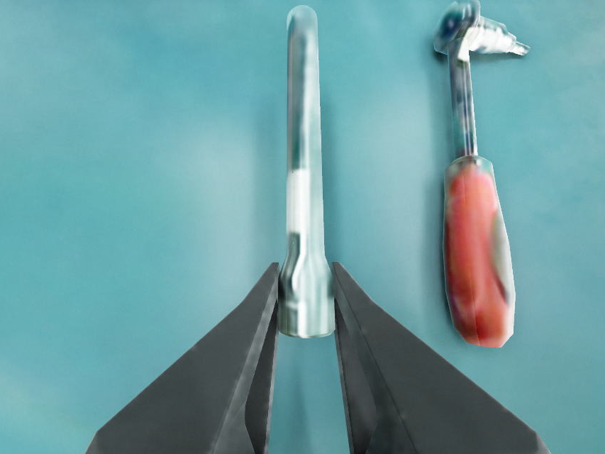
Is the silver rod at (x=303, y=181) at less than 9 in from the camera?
yes
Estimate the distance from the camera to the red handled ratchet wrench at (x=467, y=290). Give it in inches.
about 5.0 in
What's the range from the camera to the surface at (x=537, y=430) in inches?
about 5.3 in
